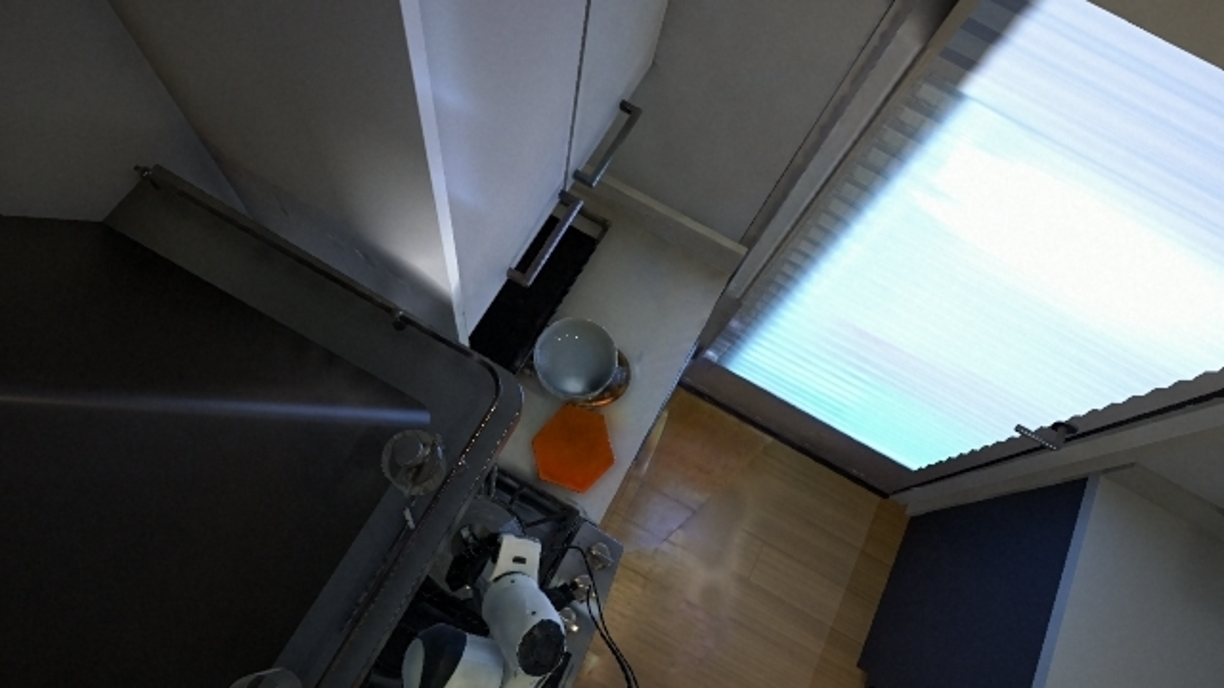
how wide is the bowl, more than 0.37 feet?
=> yes
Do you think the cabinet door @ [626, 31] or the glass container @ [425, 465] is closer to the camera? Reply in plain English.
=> Between the glass container @ [425, 465] and the cabinet door @ [626, 31], the nearer to the camera turns out to be the glass container.
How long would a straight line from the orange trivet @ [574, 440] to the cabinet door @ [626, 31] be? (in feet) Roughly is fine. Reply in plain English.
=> The orange trivet @ [574, 440] and the cabinet door @ [626, 31] are 3 feet apart.
